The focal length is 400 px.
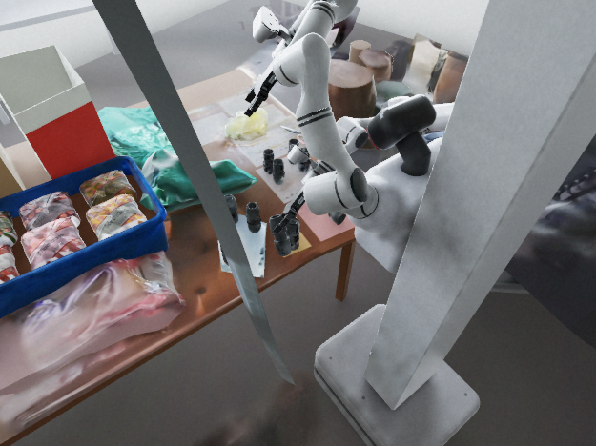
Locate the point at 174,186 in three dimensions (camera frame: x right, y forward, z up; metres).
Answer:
(-0.388, 1.277, 0.116)

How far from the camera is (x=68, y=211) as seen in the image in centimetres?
117.3

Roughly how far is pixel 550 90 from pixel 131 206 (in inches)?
41.54

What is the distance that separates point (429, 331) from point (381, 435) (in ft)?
1.995

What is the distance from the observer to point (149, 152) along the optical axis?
4.934 ft

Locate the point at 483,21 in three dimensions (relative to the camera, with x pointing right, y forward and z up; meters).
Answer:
(0.252, 0.547, 0.273)

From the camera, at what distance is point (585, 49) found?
1.534 ft

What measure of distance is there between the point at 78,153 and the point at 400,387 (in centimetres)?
125.5

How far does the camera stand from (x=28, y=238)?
1.096 meters

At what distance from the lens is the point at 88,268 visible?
3.699 ft

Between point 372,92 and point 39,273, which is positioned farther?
point 372,92

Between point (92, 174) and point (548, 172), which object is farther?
point (92, 174)

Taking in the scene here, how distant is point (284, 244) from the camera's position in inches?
44.40

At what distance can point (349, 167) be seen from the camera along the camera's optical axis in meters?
0.773

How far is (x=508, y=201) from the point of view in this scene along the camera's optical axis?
25.38 inches

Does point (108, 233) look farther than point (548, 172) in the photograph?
Yes

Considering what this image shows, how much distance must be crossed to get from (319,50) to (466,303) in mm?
670
